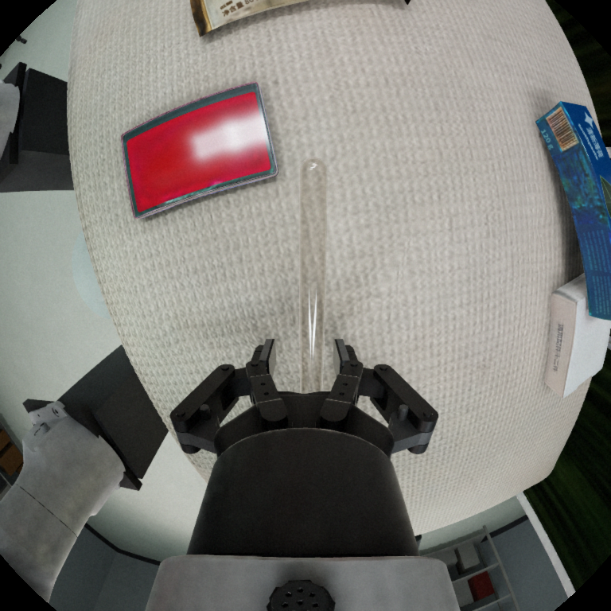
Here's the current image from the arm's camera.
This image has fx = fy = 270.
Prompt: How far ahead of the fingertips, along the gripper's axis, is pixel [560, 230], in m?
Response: Around 0.017 m

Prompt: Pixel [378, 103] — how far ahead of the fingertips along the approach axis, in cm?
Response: Around 1.8 cm

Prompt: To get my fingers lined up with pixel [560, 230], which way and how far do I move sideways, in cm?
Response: Right: 27.0 cm

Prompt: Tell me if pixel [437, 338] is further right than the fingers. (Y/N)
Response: Y

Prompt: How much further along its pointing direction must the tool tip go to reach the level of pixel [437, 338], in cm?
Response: Around 1.8 cm

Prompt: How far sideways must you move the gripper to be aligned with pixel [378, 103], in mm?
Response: Right: 57 mm

